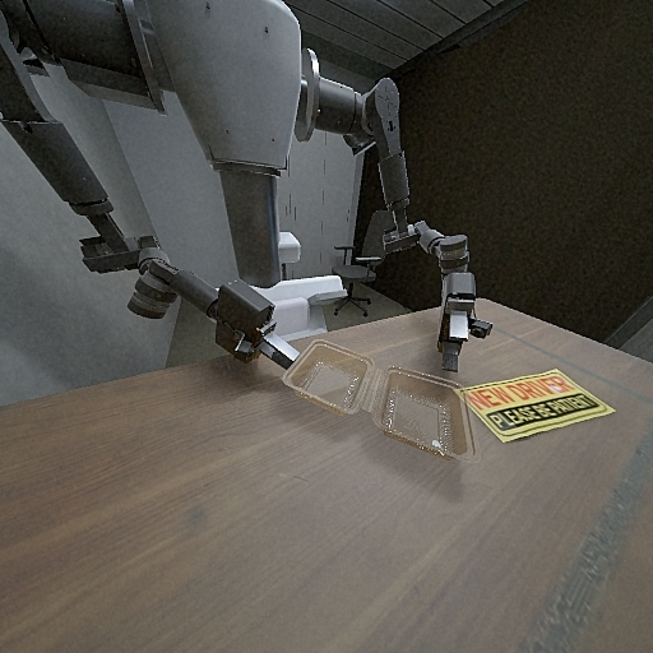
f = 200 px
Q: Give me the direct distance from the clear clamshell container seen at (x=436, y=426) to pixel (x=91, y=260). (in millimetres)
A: Around 849mm
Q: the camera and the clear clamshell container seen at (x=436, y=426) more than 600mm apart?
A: Nope
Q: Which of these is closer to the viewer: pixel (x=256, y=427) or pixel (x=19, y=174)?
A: Pixel (x=256, y=427)
